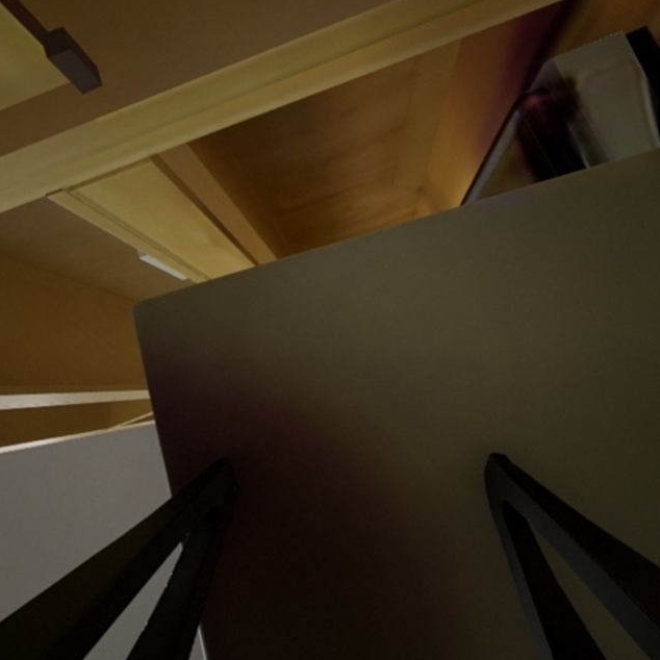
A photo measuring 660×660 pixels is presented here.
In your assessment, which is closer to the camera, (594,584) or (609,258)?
(594,584)

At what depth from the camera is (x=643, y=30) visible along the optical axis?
0.19 metres

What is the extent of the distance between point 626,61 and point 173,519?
37.5 cm

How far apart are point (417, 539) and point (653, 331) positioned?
0.12 meters

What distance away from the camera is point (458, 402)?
9.2 centimetres

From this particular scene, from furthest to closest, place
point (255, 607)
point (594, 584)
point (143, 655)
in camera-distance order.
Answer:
point (255, 607) → point (143, 655) → point (594, 584)

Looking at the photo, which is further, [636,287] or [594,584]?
[636,287]

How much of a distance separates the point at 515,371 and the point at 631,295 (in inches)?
2.22

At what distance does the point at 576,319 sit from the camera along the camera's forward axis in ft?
0.30

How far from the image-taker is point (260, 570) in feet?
0.29

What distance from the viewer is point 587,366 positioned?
88mm

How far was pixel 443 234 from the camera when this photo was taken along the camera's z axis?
10.6cm

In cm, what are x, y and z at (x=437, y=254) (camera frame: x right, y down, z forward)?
(4.5, -2.9, 10.5)

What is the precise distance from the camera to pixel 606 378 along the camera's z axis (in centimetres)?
8.6

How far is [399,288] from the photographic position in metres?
0.10

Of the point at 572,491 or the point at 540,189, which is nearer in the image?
the point at 572,491

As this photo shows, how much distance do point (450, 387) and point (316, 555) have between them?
3.08 inches

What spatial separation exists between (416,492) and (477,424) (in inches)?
1.34

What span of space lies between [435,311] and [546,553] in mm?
96

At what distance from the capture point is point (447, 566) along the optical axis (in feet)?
0.26

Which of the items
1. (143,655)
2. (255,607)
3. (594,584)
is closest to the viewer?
(594,584)

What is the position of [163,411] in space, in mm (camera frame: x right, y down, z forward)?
(-62, 33, 105)

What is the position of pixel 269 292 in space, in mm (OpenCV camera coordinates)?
(-22, -13, 110)
